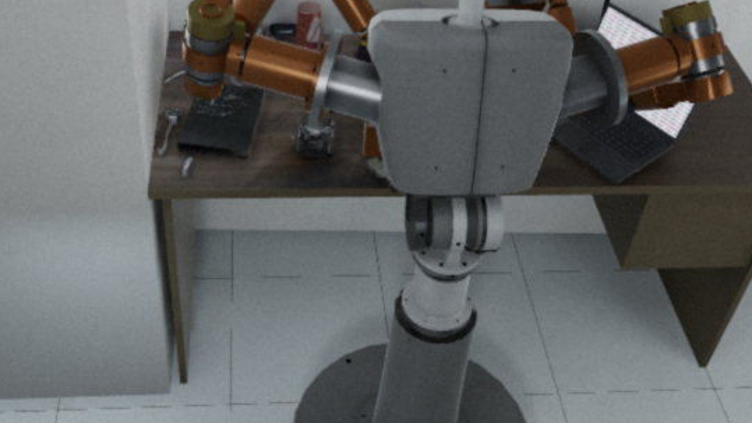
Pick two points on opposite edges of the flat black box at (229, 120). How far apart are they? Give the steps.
Real span ≈ 16.2 cm
Edge pixels: (187, 116), (256, 124)
Span in the image = √((256 - 187)² + (124 - 116)²) = 69 px
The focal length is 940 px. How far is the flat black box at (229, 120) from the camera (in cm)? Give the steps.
Depth = focal length · real span / span in the image = 940 · 16.2 / 69 = 220.7 cm
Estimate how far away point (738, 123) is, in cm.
233.1
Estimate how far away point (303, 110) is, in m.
2.267
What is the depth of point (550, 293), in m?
2.872
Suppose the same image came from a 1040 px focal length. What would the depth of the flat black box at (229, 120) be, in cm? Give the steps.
Depth = focal length · real span / span in the image = 1040 · 16.2 / 69 = 244.2 cm
